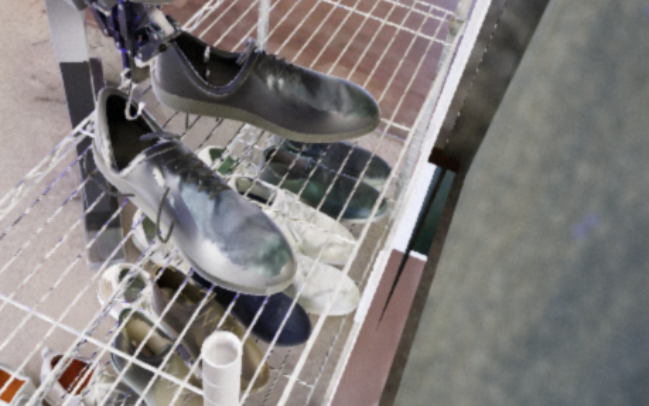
camera range to the wire shoe rack near 214,352:
14.1 inches
the point at 648,78 distance from lens:
17.7 inches
measured depth of the point at 417,17:
85.5 inches
the point at 366,29 or the point at 351,92 in front:
the point at 351,92
